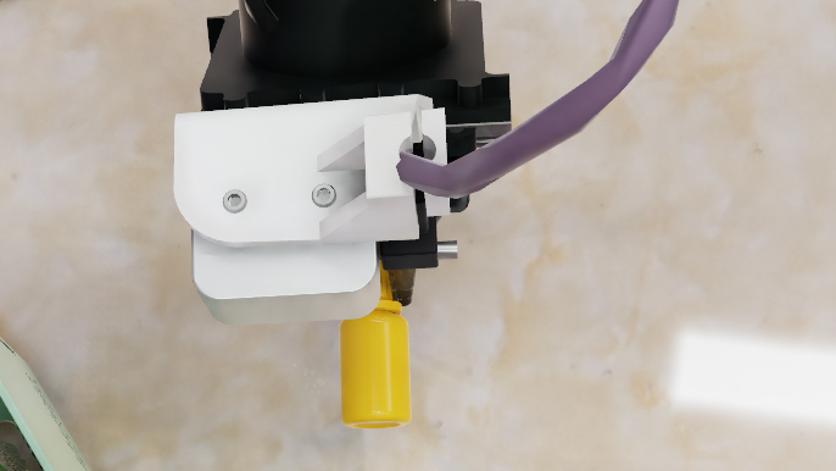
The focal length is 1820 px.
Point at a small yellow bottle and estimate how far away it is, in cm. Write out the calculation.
Pixel: (378, 404)
Edges: (340, 370), (409, 368)
Span in pixels = sqrt((409 - 340)**2 + (370 - 368)**2) = 69 px
Physical span ~ 2.1 cm
Depth = focal length * physical span / span in pixels = 1820 * 2.1 / 69 = 55.4 cm
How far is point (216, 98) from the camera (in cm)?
47.2
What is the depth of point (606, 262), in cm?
63.5
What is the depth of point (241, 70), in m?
0.48
